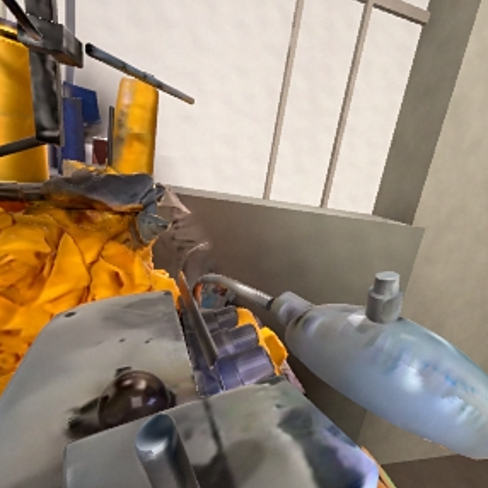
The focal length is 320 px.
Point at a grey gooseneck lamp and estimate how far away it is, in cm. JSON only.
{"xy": [412, 374], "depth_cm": 8.6}
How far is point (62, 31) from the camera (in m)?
0.201
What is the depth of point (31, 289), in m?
0.351
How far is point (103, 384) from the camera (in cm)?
15.2
